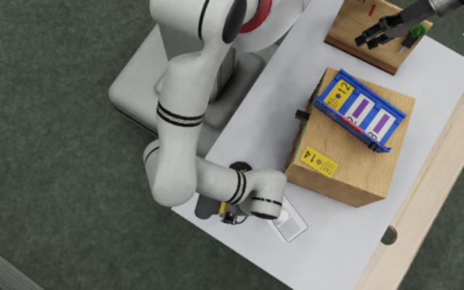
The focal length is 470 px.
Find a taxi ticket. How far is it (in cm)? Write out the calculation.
Pixel: (307, 158)
Edges: (303, 153), (334, 171)
Size in the image = √((334 - 303)² + (171 - 153)²) = 36 px
Actual size ≈ 7.6 cm
Distance from the camera = focal length · actual size / size in the image = 470 · 7.6 / 36 = 99.2 cm
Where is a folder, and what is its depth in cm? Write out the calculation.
Pixel: (365, 109)
Edges: (326, 87), (391, 134)
Size in the image = √((391 - 326)² + (134 - 87)²) = 80 px
Actual size ≈ 17.5 cm
Distance from the camera = focal length · actual size / size in the image = 470 · 17.5 / 80 = 102.8 cm
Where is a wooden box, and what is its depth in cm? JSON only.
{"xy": [352, 175], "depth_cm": 100.2}
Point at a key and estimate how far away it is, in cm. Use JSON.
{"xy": [409, 43], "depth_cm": 117.7}
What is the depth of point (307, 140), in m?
1.017
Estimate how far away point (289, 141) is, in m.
1.241
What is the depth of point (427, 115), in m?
1.267
